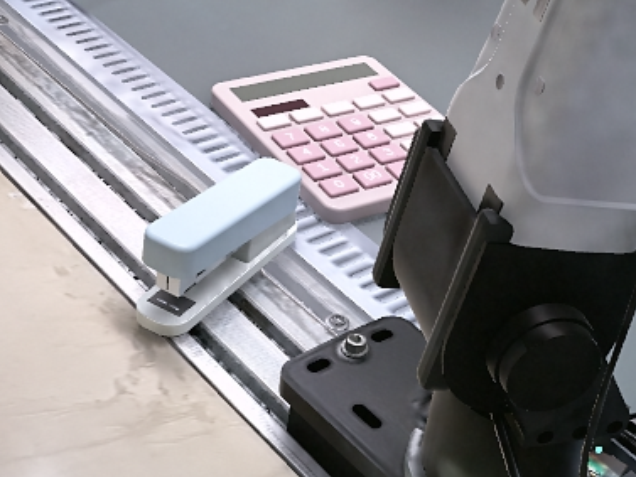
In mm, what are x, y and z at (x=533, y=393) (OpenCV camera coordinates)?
(67, 48, 378)

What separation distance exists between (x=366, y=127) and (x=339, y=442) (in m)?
0.264

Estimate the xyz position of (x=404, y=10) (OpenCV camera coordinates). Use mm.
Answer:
(62, -163, 877)

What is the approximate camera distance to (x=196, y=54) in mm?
789

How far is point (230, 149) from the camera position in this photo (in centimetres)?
70.2

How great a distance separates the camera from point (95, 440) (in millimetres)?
509

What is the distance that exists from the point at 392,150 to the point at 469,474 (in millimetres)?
288

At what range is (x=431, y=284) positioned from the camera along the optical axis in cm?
38.9

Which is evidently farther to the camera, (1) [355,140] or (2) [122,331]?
(1) [355,140]

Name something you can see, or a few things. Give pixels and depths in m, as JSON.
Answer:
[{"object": "light blue stapler", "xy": [204, 257], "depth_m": 0.553}]

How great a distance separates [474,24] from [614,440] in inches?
16.15

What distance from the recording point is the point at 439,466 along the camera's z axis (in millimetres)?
451

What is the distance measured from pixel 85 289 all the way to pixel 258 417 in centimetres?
11.5

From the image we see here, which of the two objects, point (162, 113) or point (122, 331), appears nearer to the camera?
point (122, 331)

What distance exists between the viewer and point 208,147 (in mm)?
701

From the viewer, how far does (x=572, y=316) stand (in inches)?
14.67

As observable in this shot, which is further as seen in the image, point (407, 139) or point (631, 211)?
point (407, 139)

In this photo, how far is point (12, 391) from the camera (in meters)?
0.527
